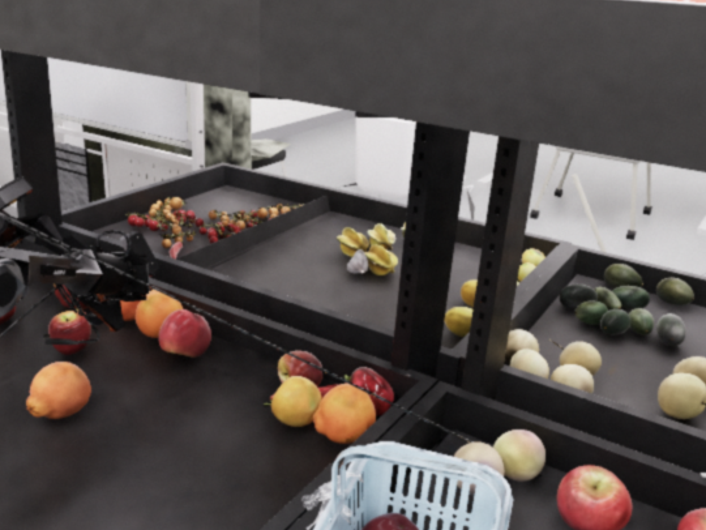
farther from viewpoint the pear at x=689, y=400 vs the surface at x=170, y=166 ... The surface at x=170, y=166
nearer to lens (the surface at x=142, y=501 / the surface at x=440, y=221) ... The surface at x=142, y=501
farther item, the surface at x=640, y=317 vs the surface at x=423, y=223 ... The surface at x=640, y=317
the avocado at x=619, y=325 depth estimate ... 1.57 m
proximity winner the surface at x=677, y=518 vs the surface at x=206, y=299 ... The surface at x=677, y=518
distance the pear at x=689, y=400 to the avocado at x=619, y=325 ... 0.32 m
